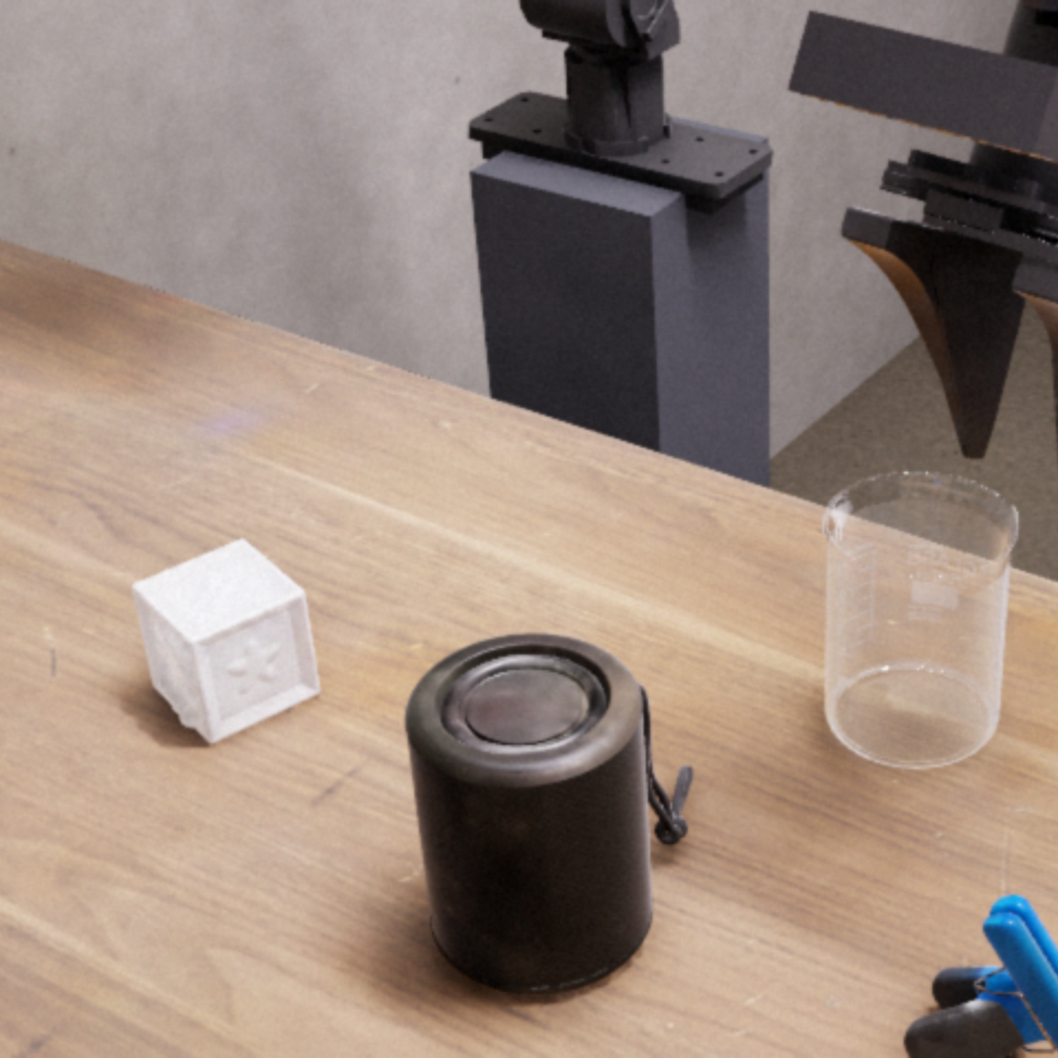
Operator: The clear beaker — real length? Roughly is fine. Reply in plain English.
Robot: Approximately 5in.
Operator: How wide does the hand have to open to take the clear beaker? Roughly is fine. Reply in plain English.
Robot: It measures about 3in.
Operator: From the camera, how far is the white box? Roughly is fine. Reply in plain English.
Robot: Its depth is about 32in.
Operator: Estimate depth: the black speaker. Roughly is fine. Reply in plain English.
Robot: Looks like 27in.
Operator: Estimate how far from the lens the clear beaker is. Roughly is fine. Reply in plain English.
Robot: Estimated at 30in.
